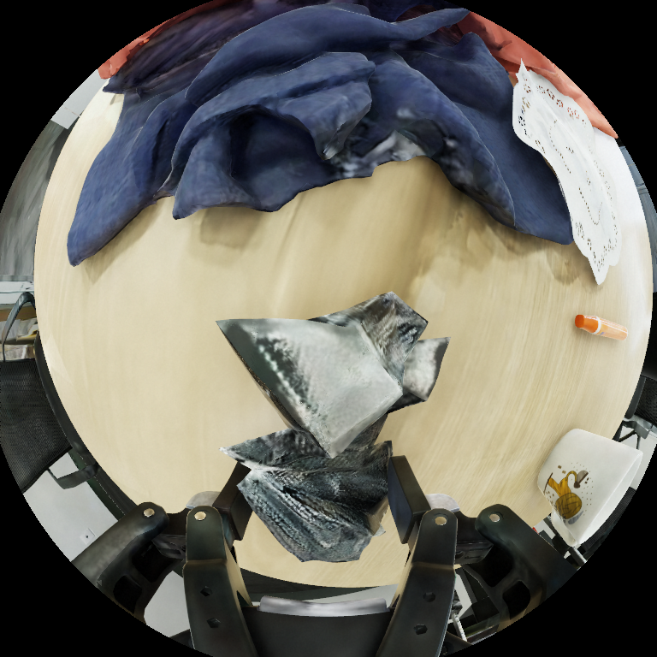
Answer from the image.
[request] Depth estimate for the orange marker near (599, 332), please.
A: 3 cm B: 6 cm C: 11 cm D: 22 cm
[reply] C
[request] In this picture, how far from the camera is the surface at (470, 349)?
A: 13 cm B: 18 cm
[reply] A
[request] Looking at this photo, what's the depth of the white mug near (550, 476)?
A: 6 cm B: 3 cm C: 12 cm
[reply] C
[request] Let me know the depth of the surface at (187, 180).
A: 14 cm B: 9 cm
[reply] B
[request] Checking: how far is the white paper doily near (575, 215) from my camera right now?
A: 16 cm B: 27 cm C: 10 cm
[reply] C
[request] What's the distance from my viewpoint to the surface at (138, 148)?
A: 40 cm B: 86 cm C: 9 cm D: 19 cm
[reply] C
